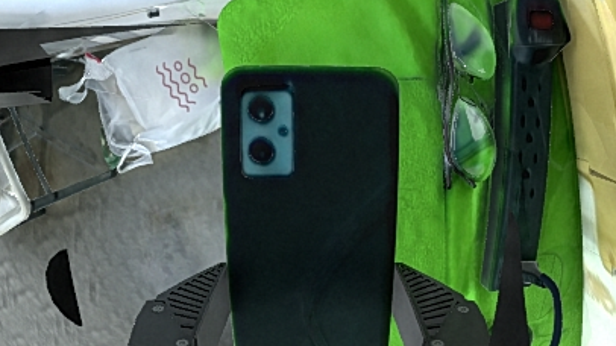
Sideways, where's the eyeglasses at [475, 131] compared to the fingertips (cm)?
My estimate is 11.9cm right.
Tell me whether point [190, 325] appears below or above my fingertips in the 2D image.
Point [190, 325] appears below the fingertips in the 2D image.
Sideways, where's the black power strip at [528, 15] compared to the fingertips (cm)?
My estimate is 15.3cm right.
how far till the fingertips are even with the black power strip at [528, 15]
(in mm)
62mm in the pointing direction.
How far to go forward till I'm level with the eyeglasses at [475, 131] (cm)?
7.9cm forward.
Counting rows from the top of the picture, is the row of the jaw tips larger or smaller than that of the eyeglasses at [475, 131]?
The row number is larger for the jaw tips.
